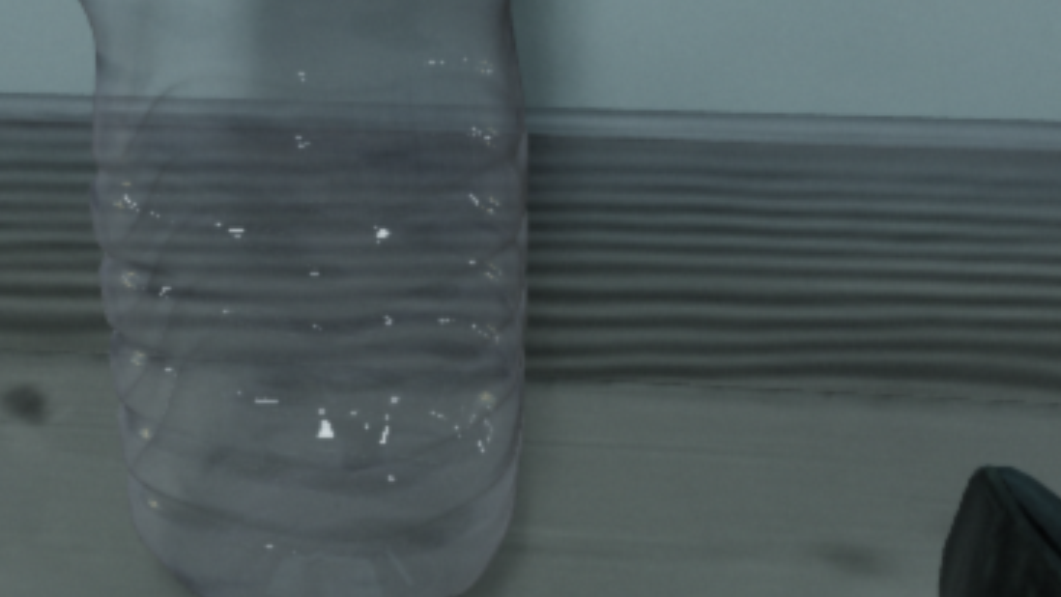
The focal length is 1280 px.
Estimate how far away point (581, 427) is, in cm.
24.0
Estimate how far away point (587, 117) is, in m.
0.244
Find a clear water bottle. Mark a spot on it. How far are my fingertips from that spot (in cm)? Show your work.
Where the fingertips would meet: pixel (357, 531), depth ≈ 10.3 cm
Clear water bottle: pixel (302, 13), depth ≈ 14.7 cm
Forward = object depth − fingertip depth = 14.7 − 10.3 = 4.4 cm
Right of the fingertips ≈ -0.8 cm
Down from the fingertips ≈ -4.8 cm
Distance = √(forward² + right² + down²) = √(4.4² + (-0.8)² + (-4.8)²) = 6.6 cm
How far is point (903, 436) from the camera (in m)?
0.236
